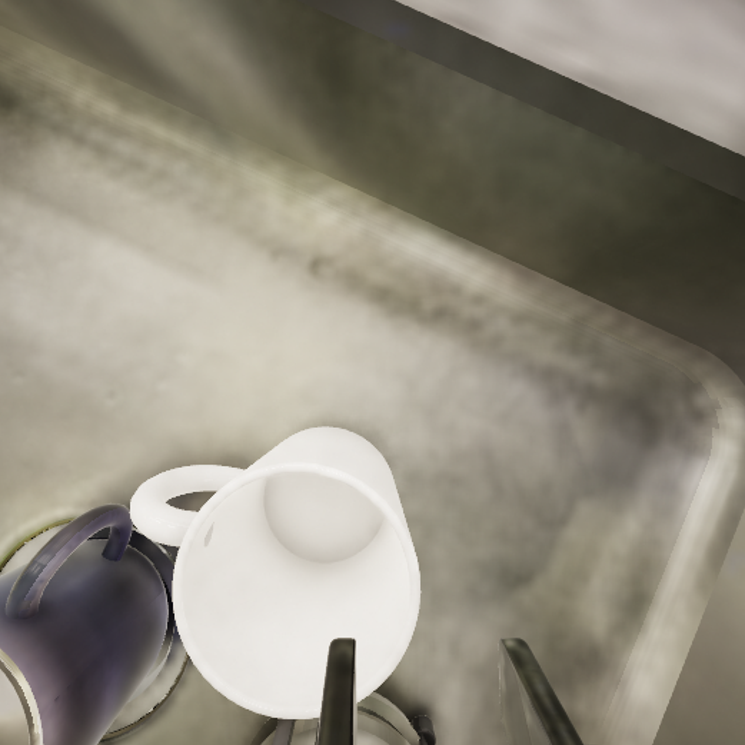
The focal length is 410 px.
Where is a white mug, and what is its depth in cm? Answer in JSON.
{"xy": [239, 569], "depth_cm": 17.2}
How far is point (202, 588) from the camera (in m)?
0.14
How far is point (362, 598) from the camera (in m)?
0.17
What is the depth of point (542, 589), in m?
0.22
